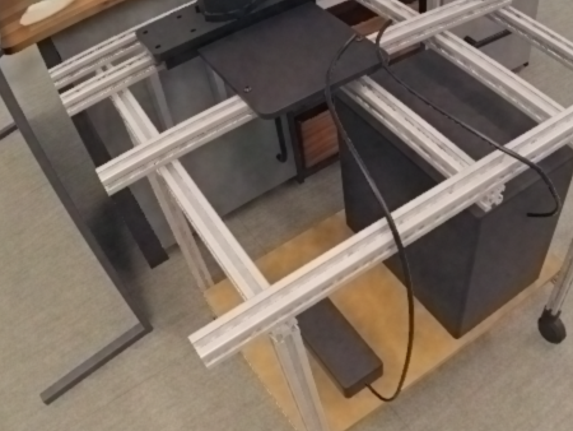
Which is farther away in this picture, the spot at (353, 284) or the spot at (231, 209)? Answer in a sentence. Comparing the spot at (353, 284) with the spot at (231, 209), the object at greater depth is the spot at (231, 209).
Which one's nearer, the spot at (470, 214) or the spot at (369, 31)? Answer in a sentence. Depth-wise, of the spot at (470, 214) and the spot at (369, 31), the nearer is the spot at (470, 214).
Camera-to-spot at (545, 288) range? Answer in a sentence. The spot at (545, 288) has a depth from the camera of 93.0 cm.
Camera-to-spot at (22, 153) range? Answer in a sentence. The range from the camera to the spot at (22, 153) is 139.5 cm.
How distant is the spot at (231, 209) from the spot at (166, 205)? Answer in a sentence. A string stretched from the spot at (166, 205) to the spot at (231, 209) would measure 41.8 cm.
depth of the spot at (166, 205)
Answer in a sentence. In camera coordinates, the spot at (166, 205) has a depth of 69.3 cm.
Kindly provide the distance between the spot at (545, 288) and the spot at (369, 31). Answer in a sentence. From the spot at (545, 288) to the spot at (369, 31) it is 55.7 cm.
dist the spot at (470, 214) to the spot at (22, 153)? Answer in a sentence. The direct distance between the spot at (470, 214) and the spot at (22, 153) works out to 122.4 cm.
